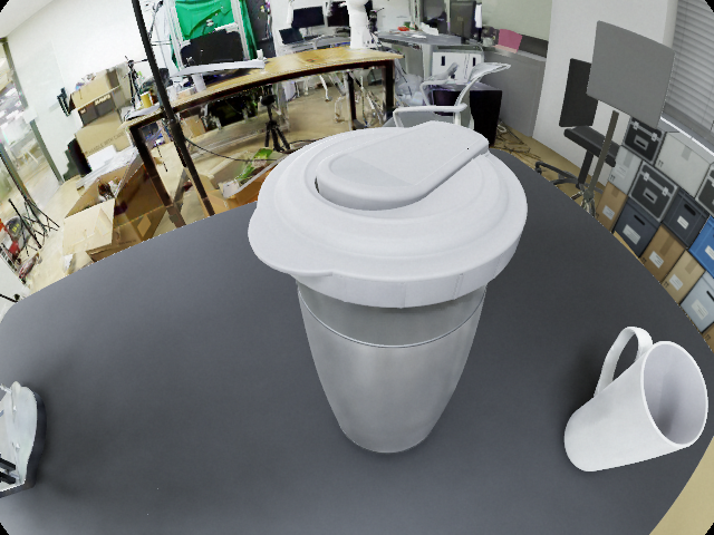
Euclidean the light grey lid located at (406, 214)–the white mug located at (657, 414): 297 millimetres
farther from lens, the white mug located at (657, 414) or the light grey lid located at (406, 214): The white mug
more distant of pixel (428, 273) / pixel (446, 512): Pixel (446, 512)
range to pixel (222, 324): 337 millimetres
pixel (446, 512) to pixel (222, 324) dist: 312 millimetres
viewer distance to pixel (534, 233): 405 millimetres
